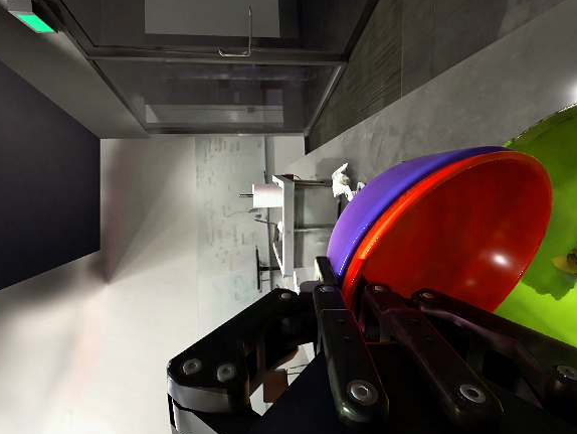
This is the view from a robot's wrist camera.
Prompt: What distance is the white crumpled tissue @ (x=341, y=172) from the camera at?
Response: 73.9cm

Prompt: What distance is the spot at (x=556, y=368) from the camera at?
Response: 8.3cm

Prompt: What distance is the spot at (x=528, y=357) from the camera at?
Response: 8.7cm

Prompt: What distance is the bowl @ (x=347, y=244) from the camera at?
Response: 13.7cm

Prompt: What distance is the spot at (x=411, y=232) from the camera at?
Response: 19.7cm

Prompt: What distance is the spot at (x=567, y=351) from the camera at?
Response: 8.8cm

